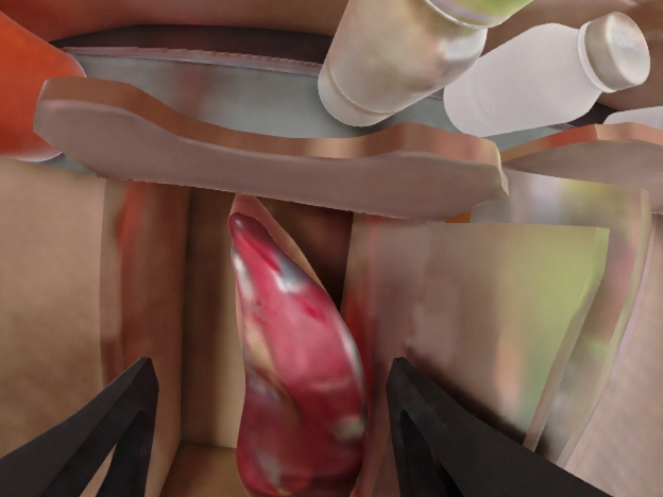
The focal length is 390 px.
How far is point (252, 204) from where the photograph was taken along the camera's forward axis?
144 mm

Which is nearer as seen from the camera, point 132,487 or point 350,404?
point 132,487

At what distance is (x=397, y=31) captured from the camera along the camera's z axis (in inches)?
4.14

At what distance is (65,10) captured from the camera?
0.533 feet

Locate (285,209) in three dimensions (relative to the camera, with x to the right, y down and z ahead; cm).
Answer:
(-2.9, -2.5, 24.4)

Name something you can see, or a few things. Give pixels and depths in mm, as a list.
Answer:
- green capped bottle (395, 45): 110 mm
- red snack pack (311, 462): 157 mm

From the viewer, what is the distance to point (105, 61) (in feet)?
0.692

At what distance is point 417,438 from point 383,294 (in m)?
0.077

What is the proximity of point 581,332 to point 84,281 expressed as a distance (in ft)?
0.452

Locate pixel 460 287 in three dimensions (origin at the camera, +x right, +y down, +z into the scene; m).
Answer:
(0.036, 0.011, 0.104)

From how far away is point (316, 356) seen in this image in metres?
0.148

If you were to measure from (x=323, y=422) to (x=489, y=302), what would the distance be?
0.103 meters

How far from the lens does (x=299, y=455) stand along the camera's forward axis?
160mm

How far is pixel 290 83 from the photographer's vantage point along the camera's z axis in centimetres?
23.3

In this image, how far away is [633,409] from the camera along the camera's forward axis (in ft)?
0.424

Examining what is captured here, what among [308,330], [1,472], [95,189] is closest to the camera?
[1,472]

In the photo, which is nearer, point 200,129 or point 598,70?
point 200,129

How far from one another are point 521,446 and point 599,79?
0.137 meters
